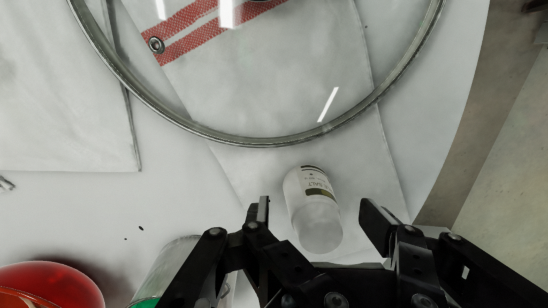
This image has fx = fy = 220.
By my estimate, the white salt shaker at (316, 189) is 0.161 metres from the camera.
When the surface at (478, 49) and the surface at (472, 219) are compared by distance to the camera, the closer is the surface at (478, 49).
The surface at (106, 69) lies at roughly 0.163 metres from the camera.
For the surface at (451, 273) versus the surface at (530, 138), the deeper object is the surface at (530, 138).
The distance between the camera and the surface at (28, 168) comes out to 0.195 metres.
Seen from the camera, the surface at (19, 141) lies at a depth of 0.185 metres.
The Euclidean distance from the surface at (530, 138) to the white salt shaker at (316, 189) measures 1.341 metres.
